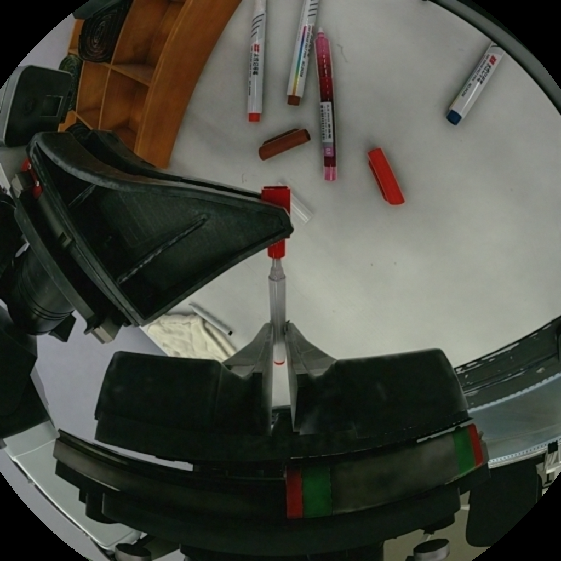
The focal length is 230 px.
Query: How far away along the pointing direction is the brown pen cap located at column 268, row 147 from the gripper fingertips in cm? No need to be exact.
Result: 10 centimeters
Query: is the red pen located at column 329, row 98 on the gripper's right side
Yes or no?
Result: Yes
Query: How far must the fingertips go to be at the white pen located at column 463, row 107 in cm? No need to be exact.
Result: 18 centimeters
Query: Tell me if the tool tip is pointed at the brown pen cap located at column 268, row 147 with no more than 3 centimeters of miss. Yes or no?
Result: No
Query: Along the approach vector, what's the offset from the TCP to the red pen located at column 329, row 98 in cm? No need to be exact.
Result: 9 centimeters
